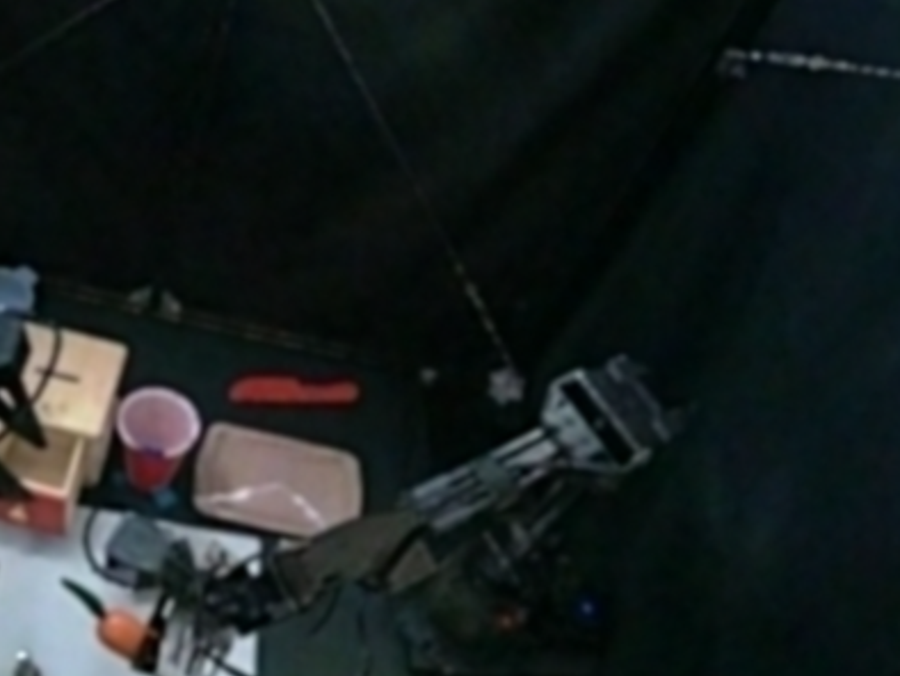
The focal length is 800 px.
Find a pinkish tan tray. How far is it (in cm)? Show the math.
Pixel: (247, 464)
Edge pixels: (196, 465), (360, 502)
Span in pixels = √((360 − 196)² + (502 − 465)²) = 168 px
Actual span ≈ 22.7 cm
Depth = focal length × actual span ÷ span in pixels = 800 × 22.7 ÷ 168 = 108.1 cm
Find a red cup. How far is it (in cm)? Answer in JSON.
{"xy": [158, 428], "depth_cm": 97.3}
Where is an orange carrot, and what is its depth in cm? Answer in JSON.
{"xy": [110, 631], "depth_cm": 64.0}
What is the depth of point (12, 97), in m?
0.908
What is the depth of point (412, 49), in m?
0.928
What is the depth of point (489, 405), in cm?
132.7
